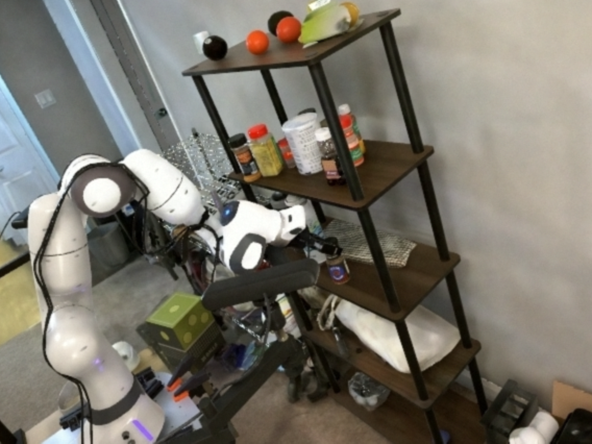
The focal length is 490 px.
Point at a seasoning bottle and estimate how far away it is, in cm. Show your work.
Location: (265, 158)
Edges: (260, 137), (275, 176)
Size in pixels = sqrt((275 - 260)^2 + (176 - 137)^2) = 42 px
Actual size: about 12.3 cm
Distance = focal length * actual size / size in pixels = 490 * 12.3 / 42 = 143.5 cm
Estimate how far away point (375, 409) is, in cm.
185.9
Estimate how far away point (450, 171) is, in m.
1.370
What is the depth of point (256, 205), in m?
1.196
